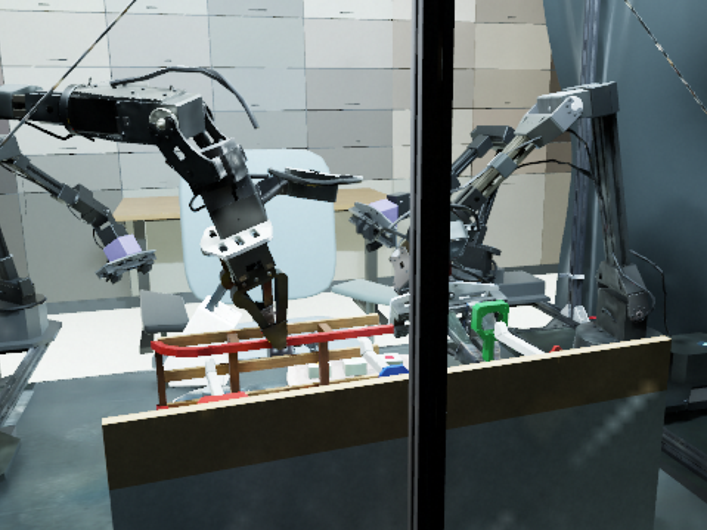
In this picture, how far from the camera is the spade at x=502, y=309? Looks like 71.9 centimetres.
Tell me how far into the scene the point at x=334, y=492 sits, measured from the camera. The point at x=334, y=492 sits about 50.0 centimetres away.
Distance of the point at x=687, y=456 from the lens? 79.5 centimetres from the camera.
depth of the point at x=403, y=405 Around 50.4 centimetres.
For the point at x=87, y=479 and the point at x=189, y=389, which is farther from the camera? The point at x=189, y=389 lies farther out.
